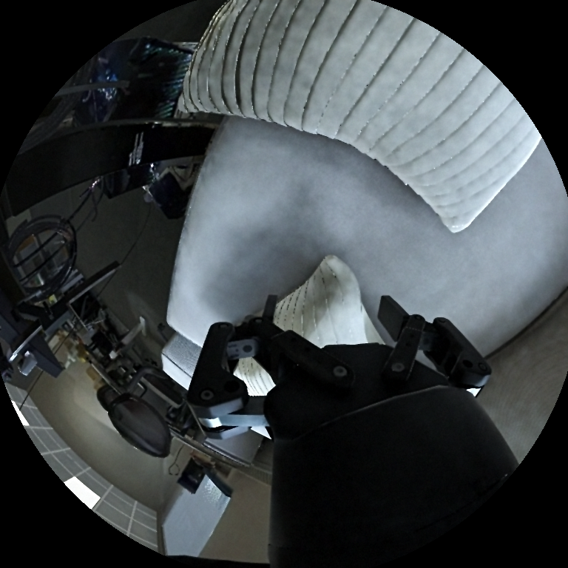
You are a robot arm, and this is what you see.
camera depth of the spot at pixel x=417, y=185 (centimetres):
11
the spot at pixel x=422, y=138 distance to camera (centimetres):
7
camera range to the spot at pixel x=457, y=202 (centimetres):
10
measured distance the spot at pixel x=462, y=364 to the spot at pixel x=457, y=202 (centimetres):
11
